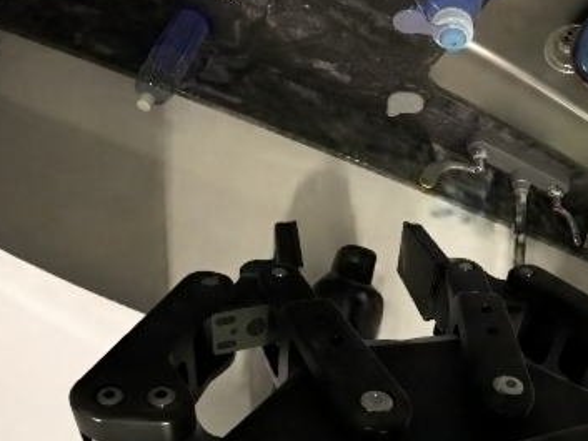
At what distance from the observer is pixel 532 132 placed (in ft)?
2.27

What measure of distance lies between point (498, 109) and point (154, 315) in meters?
0.73

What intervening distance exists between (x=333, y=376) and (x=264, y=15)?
2.013 feet

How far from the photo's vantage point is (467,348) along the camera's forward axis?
0.09 m

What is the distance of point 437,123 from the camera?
71.7cm

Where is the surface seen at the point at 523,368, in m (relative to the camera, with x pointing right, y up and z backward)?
(0.045, -0.031, -0.076)

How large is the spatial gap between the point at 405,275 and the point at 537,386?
0.284 ft

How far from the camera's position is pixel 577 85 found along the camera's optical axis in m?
0.70

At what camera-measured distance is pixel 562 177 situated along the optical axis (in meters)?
0.73

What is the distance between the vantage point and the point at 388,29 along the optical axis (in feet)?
1.84

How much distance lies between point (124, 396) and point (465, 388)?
6.6 centimetres

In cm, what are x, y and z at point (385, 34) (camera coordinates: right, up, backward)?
(13.1, 26.0, -57.0)

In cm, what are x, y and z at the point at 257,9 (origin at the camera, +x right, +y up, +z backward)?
(-5.3, 30.6, -58.4)

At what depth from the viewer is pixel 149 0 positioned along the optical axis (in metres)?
0.61

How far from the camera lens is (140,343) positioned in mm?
88

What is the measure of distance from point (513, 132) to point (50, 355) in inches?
28.62

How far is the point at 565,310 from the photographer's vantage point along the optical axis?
0.342 ft
